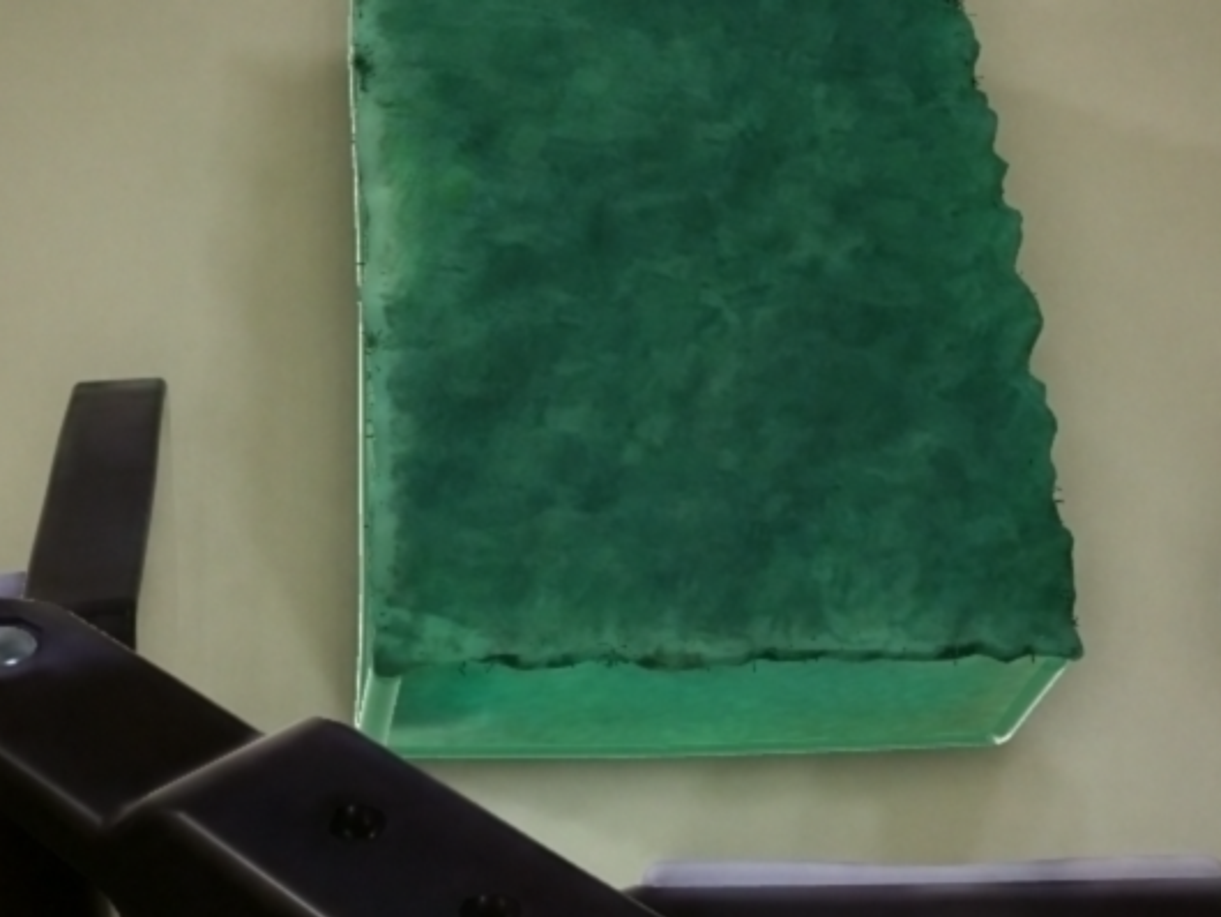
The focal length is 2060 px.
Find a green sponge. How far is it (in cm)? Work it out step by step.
Pixel: (604, 238)
Endpoints: (359, 380), (1031, 375)
Apparent span = √((1031 − 359)² + (380 − 375)²) = 672 px
Real span ≈ 6.0 cm
Distance = focal length × real span ÷ apparent span = 2060 × 6.0 ÷ 672 = 18.4 cm
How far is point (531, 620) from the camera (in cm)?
17.2
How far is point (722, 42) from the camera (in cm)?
19.8
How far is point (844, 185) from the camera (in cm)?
19.1
